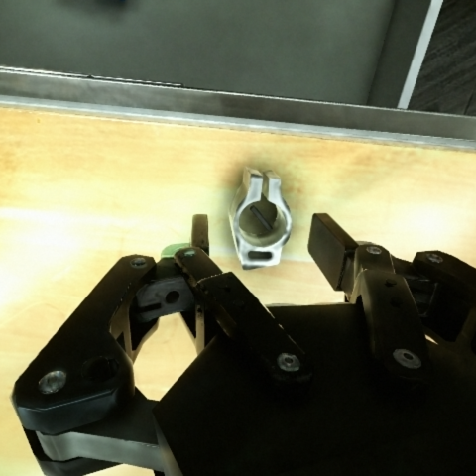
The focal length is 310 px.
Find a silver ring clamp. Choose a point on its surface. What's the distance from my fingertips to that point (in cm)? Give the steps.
Where the fingertips would meet: pixel (257, 229), depth ≈ 16.4 cm
Silver ring clamp: pixel (254, 247), depth ≈ 17.1 cm
Ahead = object depth − fingertip depth = 17.1 − 16.4 = 0.7 cm
Right of the fingertips ≈ -0.1 cm
Down from the fingertips ≈ 0.9 cm
Distance = √(ahead² + right² + down²) = √(0.7² + (-0.1)² + 0.9²) = 1.1 cm
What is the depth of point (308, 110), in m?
0.215
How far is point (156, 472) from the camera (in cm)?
6.7
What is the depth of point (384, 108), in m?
0.217
